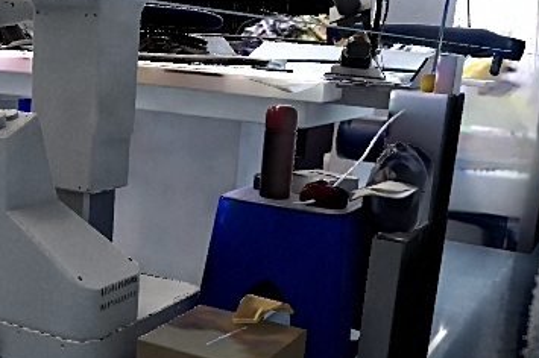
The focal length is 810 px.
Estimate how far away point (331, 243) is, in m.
1.67
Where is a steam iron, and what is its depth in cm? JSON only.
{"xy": [359, 62], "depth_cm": 192.2}
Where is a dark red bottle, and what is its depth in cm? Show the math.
Pixel: (274, 179)
Edges: (273, 200), (283, 104)
Size in the image = √((283 - 273)² + (200 - 104)²) = 97 px
Actual size ≈ 20.6 cm
Distance = focal length · actual size / size in the image = 810 · 20.6 / 97 = 172.0 cm
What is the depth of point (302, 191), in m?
1.73
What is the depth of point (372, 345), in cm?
171.3
